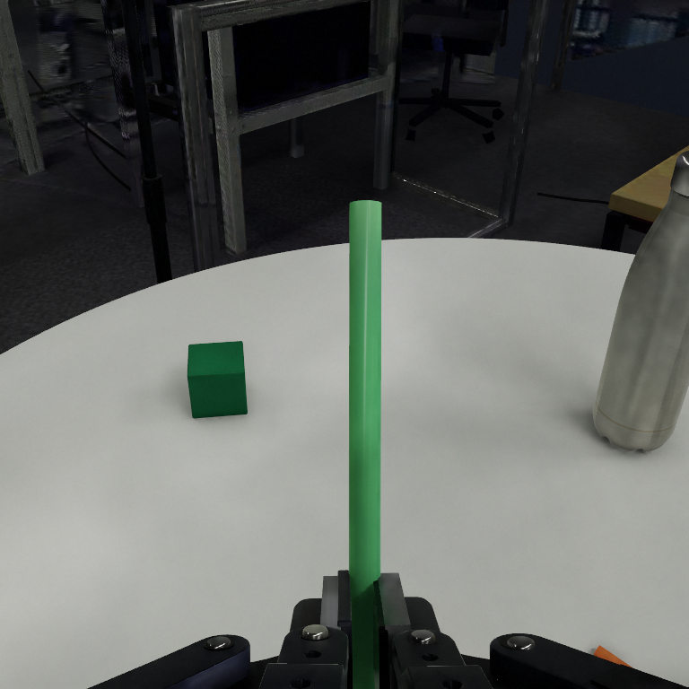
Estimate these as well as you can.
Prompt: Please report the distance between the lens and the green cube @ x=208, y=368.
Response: 0.642 m

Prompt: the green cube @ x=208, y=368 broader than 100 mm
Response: no

